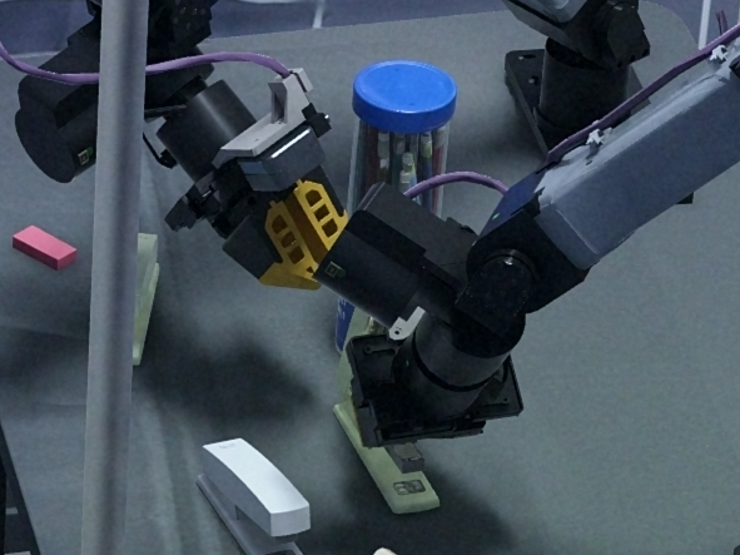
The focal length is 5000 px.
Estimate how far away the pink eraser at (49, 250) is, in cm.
362.9
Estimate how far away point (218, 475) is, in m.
3.172
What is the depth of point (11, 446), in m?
3.229
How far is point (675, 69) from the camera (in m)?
2.921
